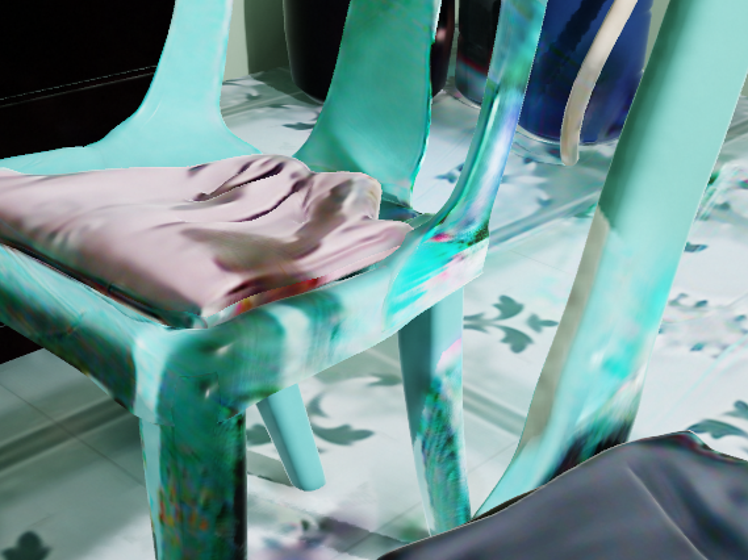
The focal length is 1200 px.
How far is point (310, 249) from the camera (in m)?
0.826
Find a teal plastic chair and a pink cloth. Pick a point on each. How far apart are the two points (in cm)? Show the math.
Teal plastic chair: pixel (430, 266), depth ≈ 88.4 cm
Pink cloth: pixel (112, 218), depth ≈ 82.2 cm
Difference across the image ≈ 21.9 cm
Depth difference = 88.4 − 82.2 = 6.2 cm
Distance = √(difference across the image² + depth difference²) = √(21.9² + 6.2²) = 22.8 cm
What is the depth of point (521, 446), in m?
0.580
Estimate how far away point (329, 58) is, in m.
2.405
